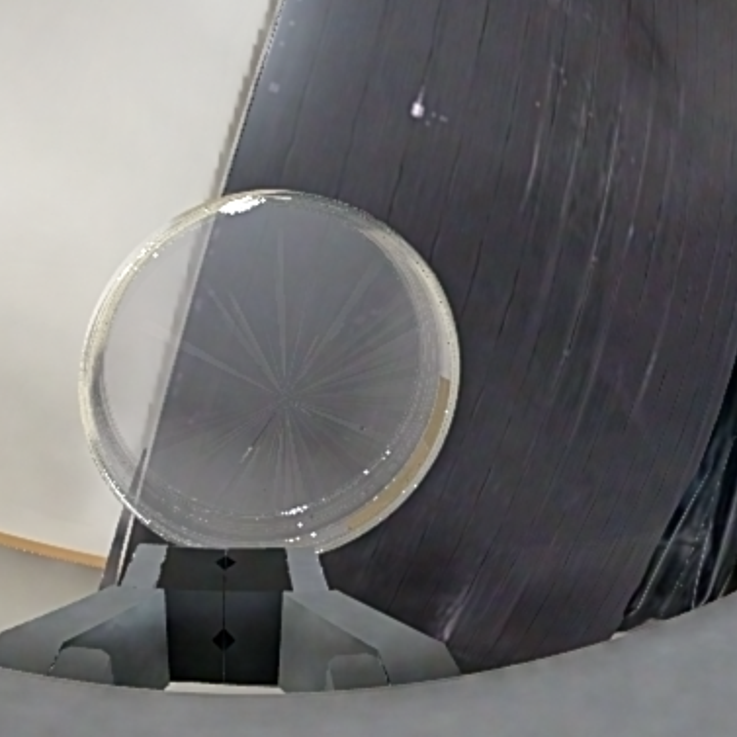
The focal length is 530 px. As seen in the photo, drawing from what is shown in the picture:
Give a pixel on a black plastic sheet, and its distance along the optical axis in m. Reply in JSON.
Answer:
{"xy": [716, 530], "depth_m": 0.267}

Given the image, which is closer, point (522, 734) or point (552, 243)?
point (522, 734)

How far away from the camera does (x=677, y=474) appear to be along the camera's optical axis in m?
0.230

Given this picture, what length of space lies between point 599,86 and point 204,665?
19.9 cm

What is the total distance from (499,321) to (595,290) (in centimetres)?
4.4

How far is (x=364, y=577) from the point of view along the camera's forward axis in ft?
0.562

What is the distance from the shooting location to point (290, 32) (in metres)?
0.118

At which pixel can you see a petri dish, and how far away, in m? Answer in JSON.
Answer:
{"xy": [255, 433], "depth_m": 0.122}

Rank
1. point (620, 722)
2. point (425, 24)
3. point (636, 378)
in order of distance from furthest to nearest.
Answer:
point (636, 378)
point (425, 24)
point (620, 722)

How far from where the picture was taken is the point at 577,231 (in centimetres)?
16.8

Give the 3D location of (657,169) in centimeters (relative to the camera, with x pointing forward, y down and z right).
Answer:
(17.9, -7.1, 11.7)

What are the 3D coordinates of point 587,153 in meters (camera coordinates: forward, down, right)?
(0.163, -0.069, 0.078)

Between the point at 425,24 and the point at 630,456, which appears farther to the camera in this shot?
the point at 630,456

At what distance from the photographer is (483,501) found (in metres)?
0.181

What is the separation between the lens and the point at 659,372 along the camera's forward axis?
0.204 metres

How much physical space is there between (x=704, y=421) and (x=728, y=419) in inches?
0.92

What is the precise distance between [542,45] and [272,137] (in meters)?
0.099

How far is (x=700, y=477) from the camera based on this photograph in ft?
0.783

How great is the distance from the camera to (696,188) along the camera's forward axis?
19.1 centimetres
